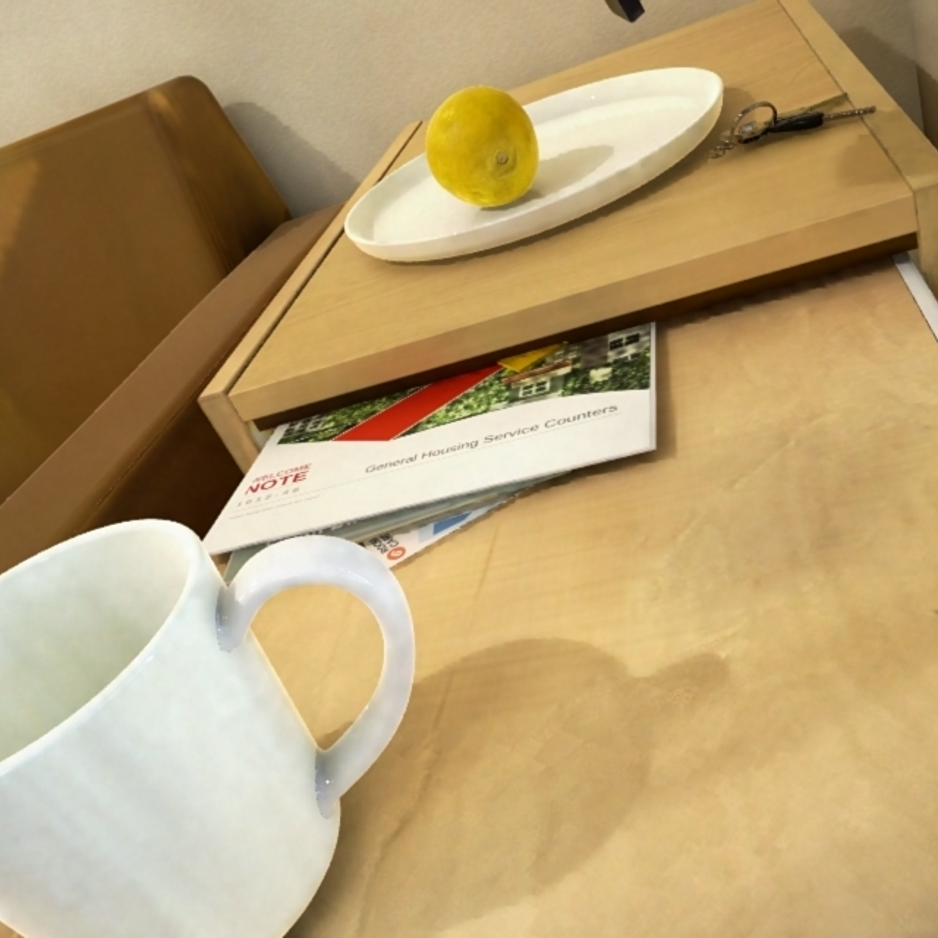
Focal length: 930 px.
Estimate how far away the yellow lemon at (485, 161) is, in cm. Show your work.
Physical size ≈ 7.0 cm
Endpoints: (462, 89), (500, 205)
Size in pixels = √((500 − 462)² + (205 − 89)²) = 122 px
Distance from the camera = focal length × physical size / size in pixels = 930 × 7.0 / 122 = 53.4 cm
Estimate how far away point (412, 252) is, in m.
0.550
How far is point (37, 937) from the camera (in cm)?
21.5
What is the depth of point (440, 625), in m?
0.336
